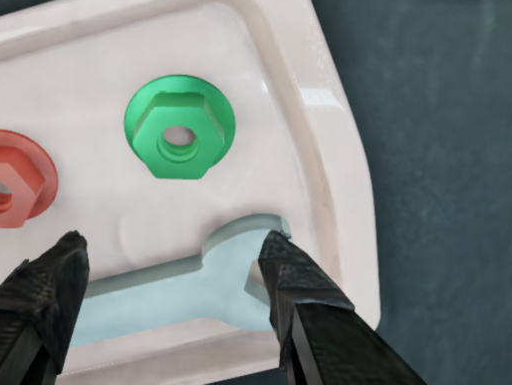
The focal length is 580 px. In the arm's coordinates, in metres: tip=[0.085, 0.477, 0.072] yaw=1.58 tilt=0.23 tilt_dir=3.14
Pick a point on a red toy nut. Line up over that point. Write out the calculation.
Red toy nut: at (28, 160)
Spot straight below the gripper: (180, 165)
Gap right in the image ≈ -0.048 m
Gap up in the image ≈ -0.004 m
Image right, in the arm's axes = (cos(yaw), sin(yaw)) = (cos(1.58), sin(1.58)) = (-0.009, 1.000)
Image up, in the arm's axes = (-sin(yaw), cos(yaw)) = (-1.000, -0.009)
Move = gap right × image right + gap up × image up = -0.048 × (-0.009, 1.000) + (-0.004) × (-1.000, -0.009) = (0.004, -0.048) m
Goal = tip + move = (0.085, 0.477) + (0.004, -0.048) = (0.089, 0.429) m
Length of the move = √(0.004² + (-0.048)²) = 0.048 m
Lined up before the move (within 0.02 m)? 0.048 ≥ 0.02, so no
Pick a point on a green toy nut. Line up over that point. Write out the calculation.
Green toy nut: at (148, 142)
Spot straight below the gripper: (180, 165)
Gap right in the image ≈ -0.009 m
Gap up in the image ≈ 0.007 m
Image right, in the arm's axes = (cos(yaw), sin(yaw)) = (cos(1.58), sin(1.58)) = (-0.009, 1.000)
Image up, in the arm's axes = (-sin(yaw), cos(yaw)) = (-1.000, -0.009)
Move = gap right × image right + gap up × image up = -0.009 × (-0.009, 1.000) + 0.007 × (-1.000, -0.009) = (-0.007, -0.009) m
Goal = tip + move = (0.085, 0.477) + (-0.007, -0.009) = (0.078, 0.468) m
Length of the move = √((-0.007)² + (-0.009)²) = 0.011 m
Lined up before the move (within 0.02 m)? 0.011 < 0.02, so yes
